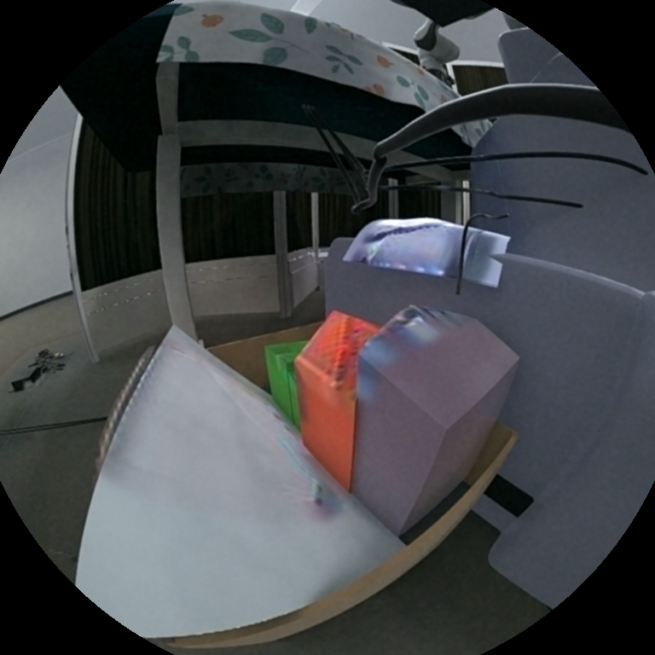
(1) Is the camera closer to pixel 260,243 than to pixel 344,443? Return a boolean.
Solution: False
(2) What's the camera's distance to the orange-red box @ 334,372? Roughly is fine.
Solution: Roughly 16 centimetres
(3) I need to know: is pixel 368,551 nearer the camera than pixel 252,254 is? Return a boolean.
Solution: True
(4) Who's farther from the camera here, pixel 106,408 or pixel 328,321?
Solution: Pixel 106,408
